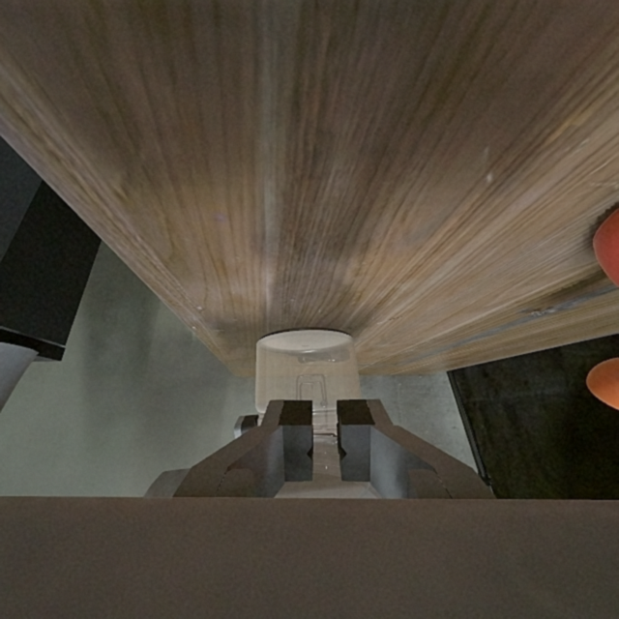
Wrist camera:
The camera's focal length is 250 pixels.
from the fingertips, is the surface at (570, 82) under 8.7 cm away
Nope
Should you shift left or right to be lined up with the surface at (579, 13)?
Should be right.
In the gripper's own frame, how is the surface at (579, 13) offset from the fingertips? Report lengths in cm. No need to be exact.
Shift 8 cm right, 13 cm up and 1 cm forward.
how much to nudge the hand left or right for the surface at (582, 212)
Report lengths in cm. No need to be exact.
Around 16 cm right.
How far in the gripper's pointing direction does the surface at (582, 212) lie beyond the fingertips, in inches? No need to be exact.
Around 3 in forward.
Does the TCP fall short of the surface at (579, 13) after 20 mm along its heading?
Nope
